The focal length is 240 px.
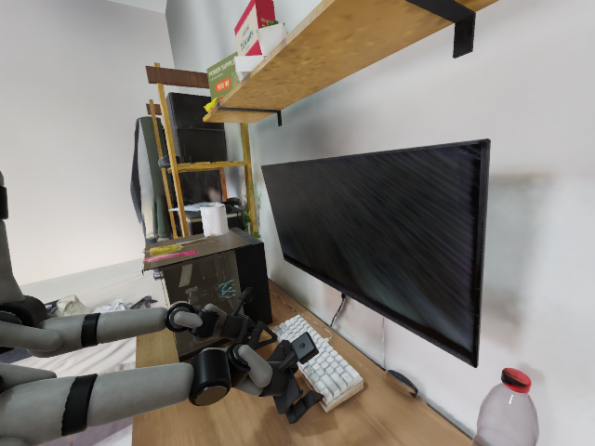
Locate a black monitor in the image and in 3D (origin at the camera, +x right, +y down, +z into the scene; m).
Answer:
(425, 226), at (0.157, 0.004, 0.292)

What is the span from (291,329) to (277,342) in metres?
0.06

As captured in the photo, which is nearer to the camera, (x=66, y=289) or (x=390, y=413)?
(x=390, y=413)

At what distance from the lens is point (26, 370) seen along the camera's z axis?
1.003 feet

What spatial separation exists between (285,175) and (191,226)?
0.68 meters

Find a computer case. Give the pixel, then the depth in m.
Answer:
(211, 249), 0.684 m

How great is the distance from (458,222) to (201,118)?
3.433ft

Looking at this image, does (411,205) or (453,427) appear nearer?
(411,205)

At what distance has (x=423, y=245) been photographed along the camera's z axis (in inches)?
11.94

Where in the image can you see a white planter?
[273,34]

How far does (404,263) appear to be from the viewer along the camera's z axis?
1.110 ft

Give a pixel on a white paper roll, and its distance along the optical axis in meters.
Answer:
[209, 219], 0.814 meters

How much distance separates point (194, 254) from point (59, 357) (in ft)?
3.21

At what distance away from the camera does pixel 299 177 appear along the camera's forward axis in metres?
0.48

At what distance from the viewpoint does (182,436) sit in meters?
0.48

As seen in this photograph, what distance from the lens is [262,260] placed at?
731 mm

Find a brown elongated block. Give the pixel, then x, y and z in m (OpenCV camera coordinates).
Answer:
[413,393], at (0.246, 0.363, 0.506)

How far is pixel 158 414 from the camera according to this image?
1.716 feet

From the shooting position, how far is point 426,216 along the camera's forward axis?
286 millimetres

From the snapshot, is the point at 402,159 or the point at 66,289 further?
the point at 66,289

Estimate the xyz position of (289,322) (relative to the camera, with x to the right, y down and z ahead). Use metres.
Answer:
(-0.025, 0.316, 0.750)

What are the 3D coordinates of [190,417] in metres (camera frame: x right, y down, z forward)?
(-0.231, 0.420, 0.512)
